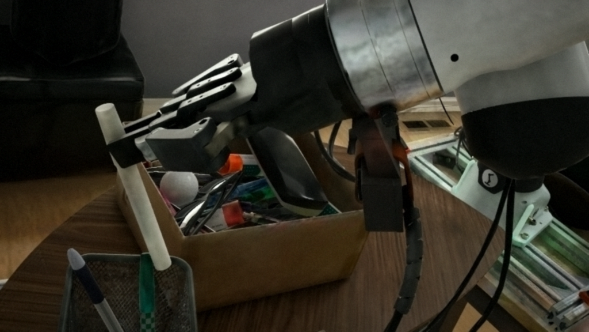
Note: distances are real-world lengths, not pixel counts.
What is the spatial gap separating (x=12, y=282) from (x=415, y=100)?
1.456ft

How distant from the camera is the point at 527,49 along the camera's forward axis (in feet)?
1.11

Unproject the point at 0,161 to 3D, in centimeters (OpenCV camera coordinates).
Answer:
(-99.4, -1.5, 204.8)

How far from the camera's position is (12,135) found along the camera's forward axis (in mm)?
2004

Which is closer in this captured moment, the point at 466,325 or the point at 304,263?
the point at 304,263

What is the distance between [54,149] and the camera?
2.11m

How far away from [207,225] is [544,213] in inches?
33.21

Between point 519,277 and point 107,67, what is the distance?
5.126 ft

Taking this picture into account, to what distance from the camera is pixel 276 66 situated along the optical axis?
0.37 meters

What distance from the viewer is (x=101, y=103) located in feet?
6.80

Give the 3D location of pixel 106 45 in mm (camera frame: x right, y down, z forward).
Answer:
(-662, -422, 2125)

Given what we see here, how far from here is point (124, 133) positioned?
17.20 inches

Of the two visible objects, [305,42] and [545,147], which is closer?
[305,42]

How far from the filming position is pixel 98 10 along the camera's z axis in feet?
6.57

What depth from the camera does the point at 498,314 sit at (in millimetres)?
1110

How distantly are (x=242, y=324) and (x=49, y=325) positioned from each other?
18.5 centimetres

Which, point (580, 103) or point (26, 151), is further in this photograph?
point (26, 151)
